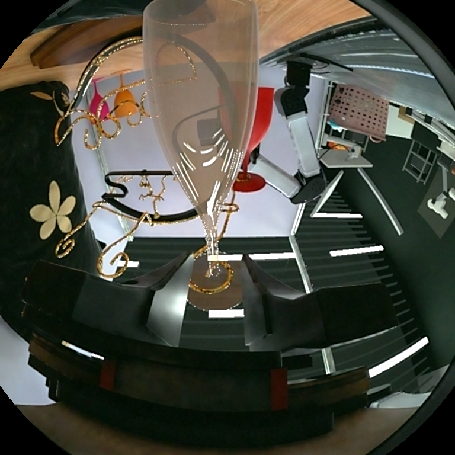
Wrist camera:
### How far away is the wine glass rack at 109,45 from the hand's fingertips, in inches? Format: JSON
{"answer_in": 10}

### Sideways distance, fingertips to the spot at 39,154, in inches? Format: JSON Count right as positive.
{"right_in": -12}

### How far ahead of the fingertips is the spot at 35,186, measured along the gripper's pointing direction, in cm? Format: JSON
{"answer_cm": 8}

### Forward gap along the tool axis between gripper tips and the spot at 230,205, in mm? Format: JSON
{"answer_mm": 114}

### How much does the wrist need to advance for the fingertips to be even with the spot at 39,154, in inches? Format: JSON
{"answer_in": 5}

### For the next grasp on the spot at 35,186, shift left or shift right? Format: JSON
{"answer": "left"}

